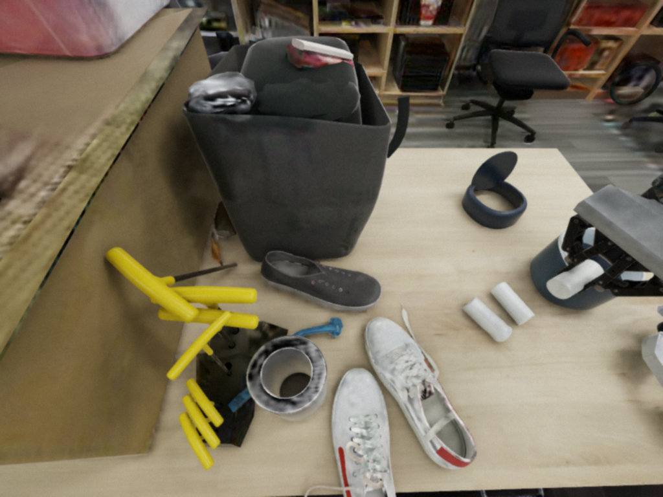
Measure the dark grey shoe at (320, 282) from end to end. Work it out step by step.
True size ~ 23.9 cm
Opposite edges: (260, 267), (379, 298)
Size in pixels = sqrt((379 - 260)**2 + (298 - 267)**2) = 123 px
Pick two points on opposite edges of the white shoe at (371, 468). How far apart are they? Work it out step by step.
True size ~ 3.6 cm
Opposite edges: (356, 471), (383, 466)
Size in pixels = sqrt((383 - 356)**2 + (471 - 466)**2) = 27 px
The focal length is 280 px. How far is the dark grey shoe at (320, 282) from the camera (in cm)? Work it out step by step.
Distance = focal length * true size / size in pixels = 280 * 23.9 / 123 = 54.4 cm
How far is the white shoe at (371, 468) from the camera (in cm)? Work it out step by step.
Distance = focal length * true size / size in pixels = 280 * 3.6 / 27 = 37.3 cm
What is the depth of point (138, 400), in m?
0.39
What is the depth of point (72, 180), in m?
0.28
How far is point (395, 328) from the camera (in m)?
0.50
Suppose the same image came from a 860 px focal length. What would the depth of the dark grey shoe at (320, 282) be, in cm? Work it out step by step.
Distance = focal length * true size / size in pixels = 860 * 23.9 / 123 = 167.1 cm
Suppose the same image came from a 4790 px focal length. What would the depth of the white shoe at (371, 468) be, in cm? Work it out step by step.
Distance = focal length * true size / size in pixels = 4790 * 3.6 / 27 = 638.7 cm
